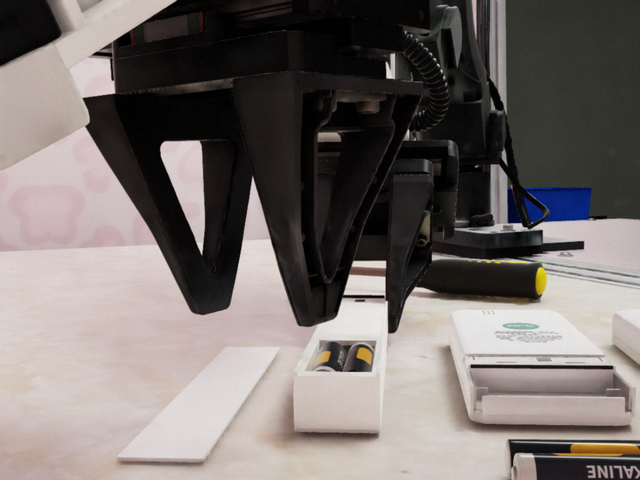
The range from the camera to pixel (484, 305) is 50 centimeters.
The range from the camera to the white remote control at (541, 371) is 28 centimeters.
When the black screwdriver at (496, 285) and pixel (185, 176) are compared by camera distance, the farther is pixel (185, 176).
Depth-wise, of pixel (52, 25) and pixel (571, 289), the nearer is pixel (52, 25).
Between pixel (571, 289) and the white remote control at (541, 371), the distance is 30 centimeters.
For pixel (88, 157) versus pixel (111, 462), the deeper object is pixel (88, 157).
Pixel (17, 38) lies at roughly 18 centimeters from the camera.
